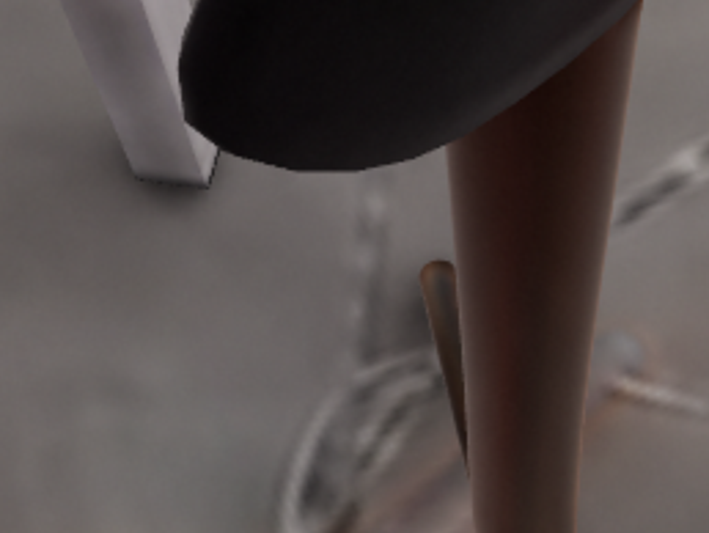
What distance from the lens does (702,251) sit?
2.841 ft

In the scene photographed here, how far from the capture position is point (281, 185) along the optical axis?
0.912 meters

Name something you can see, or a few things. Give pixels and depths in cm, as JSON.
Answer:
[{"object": "brown wooden coat rack", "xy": [561, 146], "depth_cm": 23.6}]

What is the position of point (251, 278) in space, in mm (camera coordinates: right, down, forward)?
(-60, 7, 887)

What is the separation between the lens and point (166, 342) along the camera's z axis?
2.870 feet

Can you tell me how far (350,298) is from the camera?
87.5 centimetres

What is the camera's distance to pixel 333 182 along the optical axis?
2.983 feet

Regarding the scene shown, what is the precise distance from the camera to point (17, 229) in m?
0.916

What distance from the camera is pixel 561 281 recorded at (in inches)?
11.28

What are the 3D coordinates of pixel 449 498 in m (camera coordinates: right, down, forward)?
(0.053, 0.128, 0.818)

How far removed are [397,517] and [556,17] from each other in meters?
0.675

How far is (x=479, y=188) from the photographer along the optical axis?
0.256 meters

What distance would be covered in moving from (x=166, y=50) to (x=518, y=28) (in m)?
0.655
